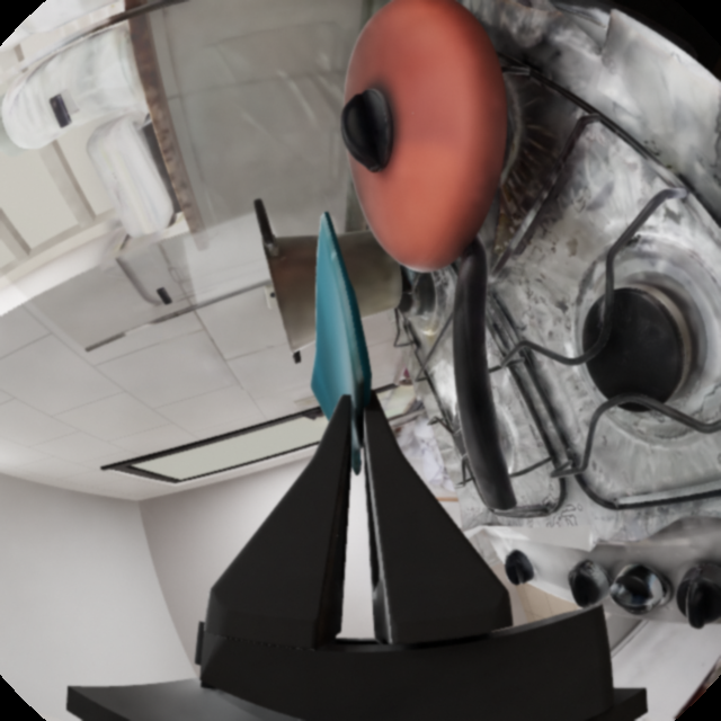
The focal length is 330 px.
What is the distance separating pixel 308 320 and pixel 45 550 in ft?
6.103

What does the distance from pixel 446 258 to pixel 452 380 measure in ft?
0.785

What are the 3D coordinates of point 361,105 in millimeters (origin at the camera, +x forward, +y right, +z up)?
(190, 0, 186)

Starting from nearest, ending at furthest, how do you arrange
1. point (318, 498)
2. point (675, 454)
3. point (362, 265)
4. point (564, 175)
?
point (318, 498), point (675, 454), point (564, 175), point (362, 265)

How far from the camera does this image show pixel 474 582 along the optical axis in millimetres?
41

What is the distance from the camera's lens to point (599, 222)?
0.495ft

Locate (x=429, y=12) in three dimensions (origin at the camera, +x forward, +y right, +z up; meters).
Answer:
(0.109, 0.039, 0.197)

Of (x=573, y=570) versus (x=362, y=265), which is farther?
(x=362, y=265)

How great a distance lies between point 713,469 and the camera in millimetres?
100

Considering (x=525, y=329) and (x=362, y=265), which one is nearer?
(x=525, y=329)

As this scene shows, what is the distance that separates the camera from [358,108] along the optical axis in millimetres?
190

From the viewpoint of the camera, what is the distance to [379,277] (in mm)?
361

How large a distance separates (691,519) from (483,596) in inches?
8.74

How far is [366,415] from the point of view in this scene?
0.293ft

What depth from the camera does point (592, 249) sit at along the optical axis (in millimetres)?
163

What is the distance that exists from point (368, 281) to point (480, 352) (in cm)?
22.6

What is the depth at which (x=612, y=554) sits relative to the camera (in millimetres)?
192
